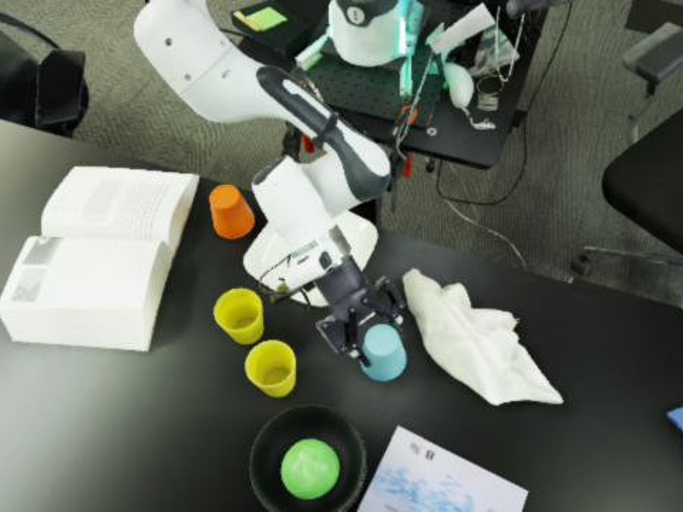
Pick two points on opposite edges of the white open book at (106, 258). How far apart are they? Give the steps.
Actual size ~ 24.7 cm
Edge pixels: (32, 236), (167, 276)
Apparent size = sqrt((167 - 32)**2 + (276 - 236)**2) = 141 px
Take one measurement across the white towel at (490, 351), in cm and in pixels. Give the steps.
Actual size ~ 31.4 cm
Edge pixels: (405, 291), (562, 402)
Apparent size = sqrt((562 - 405)**2 + (402 - 291)**2) = 192 px
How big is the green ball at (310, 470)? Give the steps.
Actual size ~ 7.9 cm
Edge pixels: (310, 439), (310, 499)
Apparent size = 499 - 439 = 60 px
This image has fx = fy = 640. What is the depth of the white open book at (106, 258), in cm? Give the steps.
Depth = focal length * actual size / apparent size = 640 * 24.7 / 141 = 112.1 cm
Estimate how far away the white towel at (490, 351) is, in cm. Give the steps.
Depth = focal length * actual size / apparent size = 640 * 31.4 / 192 = 104.7 cm
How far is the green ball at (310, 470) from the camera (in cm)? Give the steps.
Depth = focal length * actual size / apparent size = 640 * 7.9 / 60 = 84.3 cm
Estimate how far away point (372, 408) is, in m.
1.040
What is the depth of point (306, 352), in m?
1.091
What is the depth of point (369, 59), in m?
1.234
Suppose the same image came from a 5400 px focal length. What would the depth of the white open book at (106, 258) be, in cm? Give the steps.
Depth = focal length * actual size / apparent size = 5400 * 24.7 / 141 = 946.0 cm
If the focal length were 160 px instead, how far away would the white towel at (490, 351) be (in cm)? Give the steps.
Depth = focal length * actual size / apparent size = 160 * 31.4 / 192 = 26.2 cm
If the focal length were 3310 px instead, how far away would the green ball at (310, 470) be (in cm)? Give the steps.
Depth = focal length * actual size / apparent size = 3310 * 7.9 / 60 = 435.8 cm
